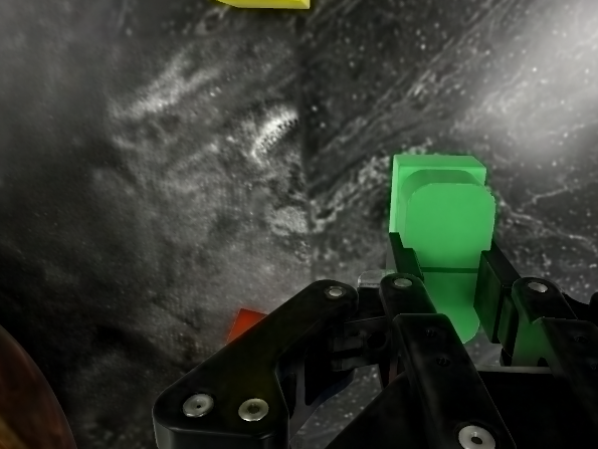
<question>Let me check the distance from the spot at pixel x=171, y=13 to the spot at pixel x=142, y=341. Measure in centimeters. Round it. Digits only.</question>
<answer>17</answer>
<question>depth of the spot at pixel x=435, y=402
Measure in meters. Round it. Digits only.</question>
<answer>0.08</answer>
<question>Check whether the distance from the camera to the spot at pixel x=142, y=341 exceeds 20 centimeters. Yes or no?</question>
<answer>yes</answer>
